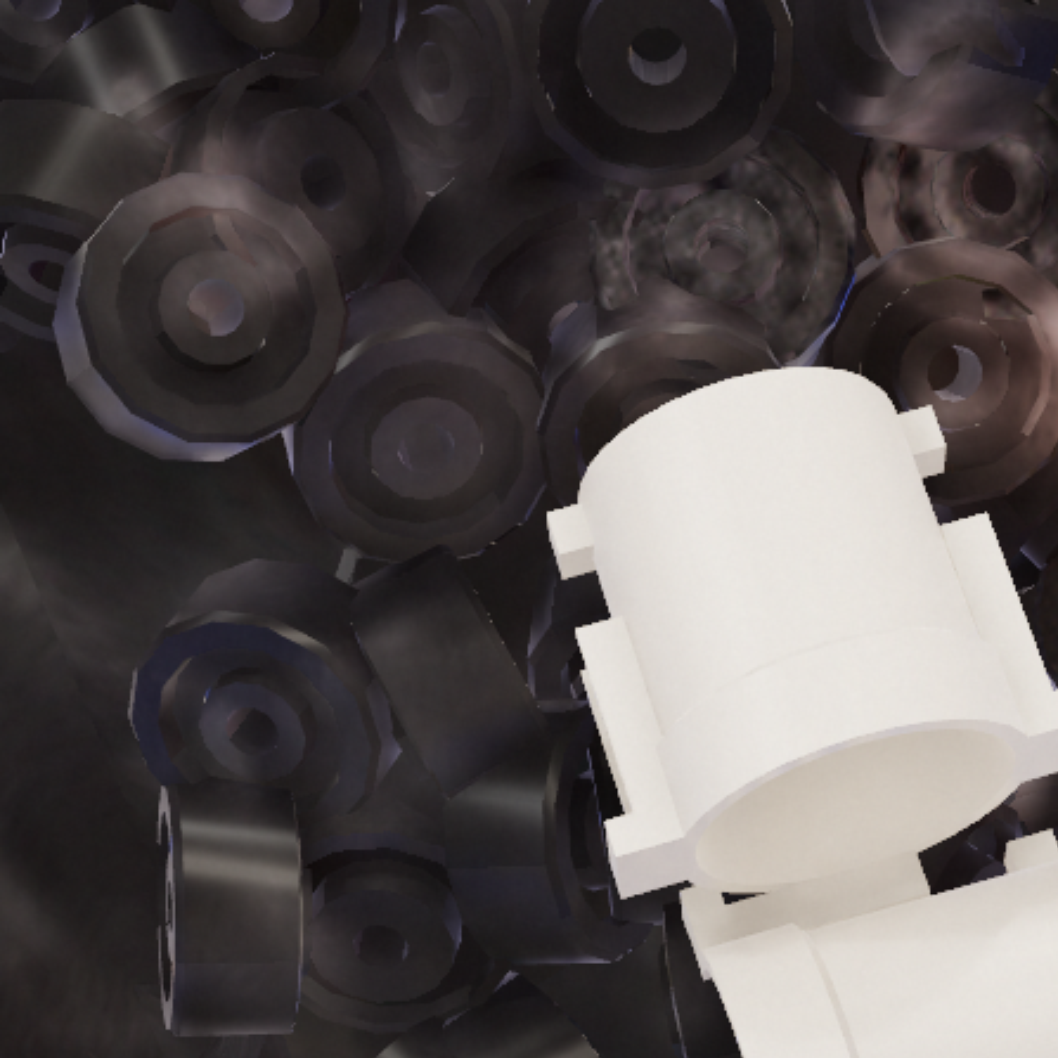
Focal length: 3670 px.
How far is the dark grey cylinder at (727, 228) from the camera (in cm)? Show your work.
Actual span ~ 2.8 cm
Opposite edges: (604, 189), (854, 268)
Span in pixels = sqrt((854 - 604)**2 + (268 - 189)**2) = 262 px
Depth = focal length * actual span / span in pixels = 3670 * 2.8 / 262 = 39.2 cm
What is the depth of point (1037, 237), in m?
0.393
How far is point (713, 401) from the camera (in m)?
0.370
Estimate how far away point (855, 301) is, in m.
0.388
